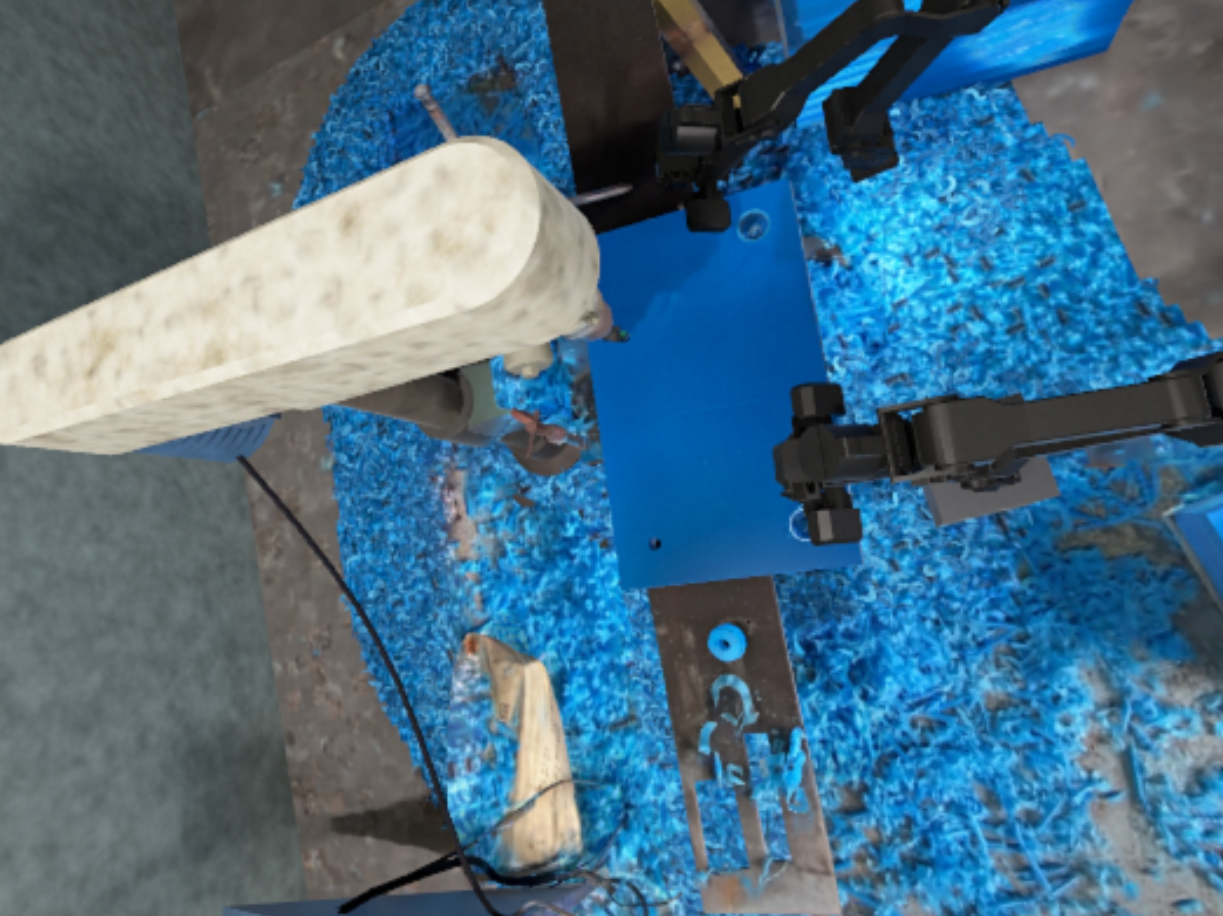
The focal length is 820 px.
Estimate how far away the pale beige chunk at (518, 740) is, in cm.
180.1
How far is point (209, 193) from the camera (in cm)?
251.4
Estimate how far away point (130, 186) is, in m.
2.259
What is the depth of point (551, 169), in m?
1.985
